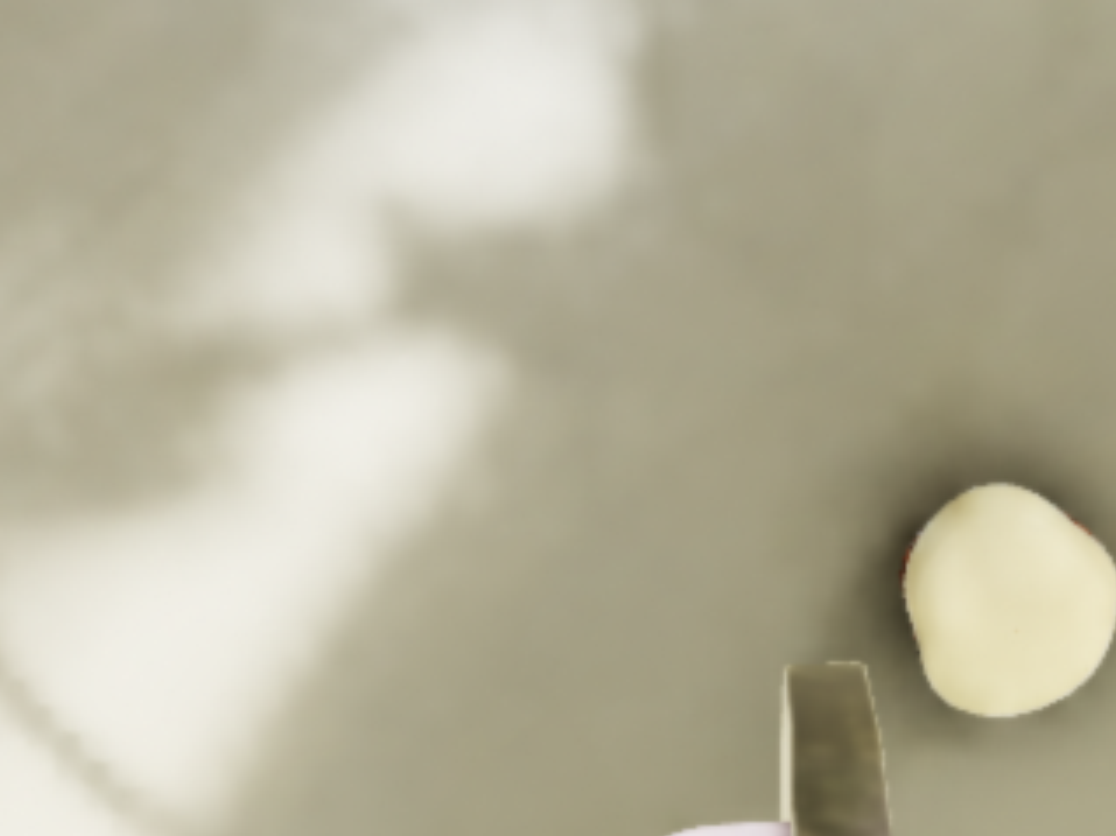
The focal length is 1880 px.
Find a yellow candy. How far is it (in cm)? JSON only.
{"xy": [991, 564], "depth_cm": 19.8}
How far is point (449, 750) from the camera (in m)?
0.217
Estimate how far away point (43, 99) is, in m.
0.189
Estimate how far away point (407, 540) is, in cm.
20.8
